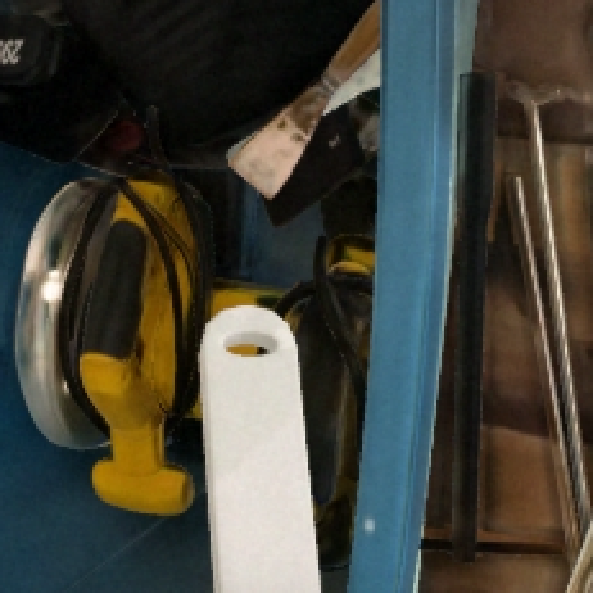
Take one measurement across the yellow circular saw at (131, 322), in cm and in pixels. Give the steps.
Actual size ≈ 27.0 cm
Edges: (74, 448), (202, 169)
Size in the image = sqrt((202 - 74)^2 + (448 - 169)^2) = 307 px
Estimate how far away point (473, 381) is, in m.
0.436
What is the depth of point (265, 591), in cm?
21.0
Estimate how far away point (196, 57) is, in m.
0.693
